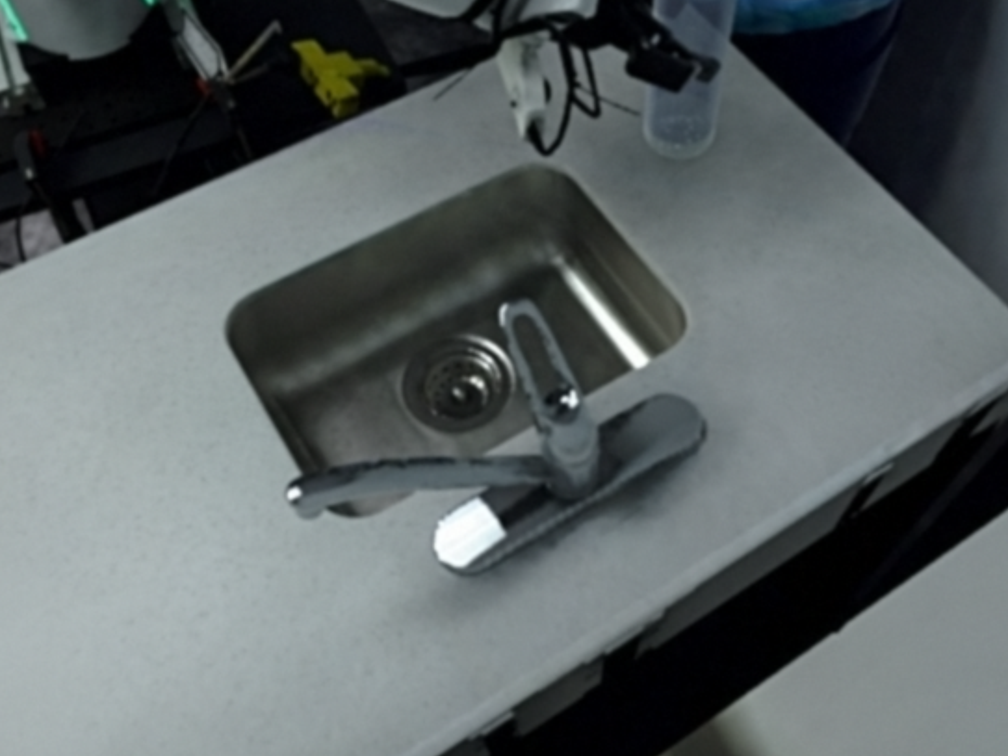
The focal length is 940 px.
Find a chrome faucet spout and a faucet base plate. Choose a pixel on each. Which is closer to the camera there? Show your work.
Chrome faucet spout: pixel (368, 482), depth: about 64.3 cm
Faucet base plate: pixel (461, 530), depth: about 75.9 cm
Comparison: 64.3 < 75.9
Closer: chrome faucet spout
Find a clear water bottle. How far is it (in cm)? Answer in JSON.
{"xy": [689, 127], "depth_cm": 92.4}
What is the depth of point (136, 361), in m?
0.848
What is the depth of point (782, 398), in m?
0.833
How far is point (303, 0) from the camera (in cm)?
121.6
